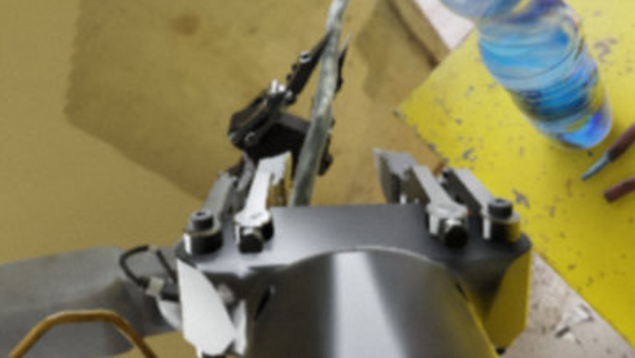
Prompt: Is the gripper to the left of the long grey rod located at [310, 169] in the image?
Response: no

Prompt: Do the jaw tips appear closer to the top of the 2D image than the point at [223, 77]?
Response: no

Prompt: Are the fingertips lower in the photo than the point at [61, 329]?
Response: no

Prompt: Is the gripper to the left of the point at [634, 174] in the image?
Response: yes

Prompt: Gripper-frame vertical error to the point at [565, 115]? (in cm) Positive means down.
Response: 1.6

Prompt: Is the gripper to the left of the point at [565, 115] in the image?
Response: yes

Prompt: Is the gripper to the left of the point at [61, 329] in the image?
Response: no

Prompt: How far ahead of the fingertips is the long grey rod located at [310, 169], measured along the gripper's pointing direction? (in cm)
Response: 4.7

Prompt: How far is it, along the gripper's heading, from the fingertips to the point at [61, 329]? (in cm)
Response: 15.1

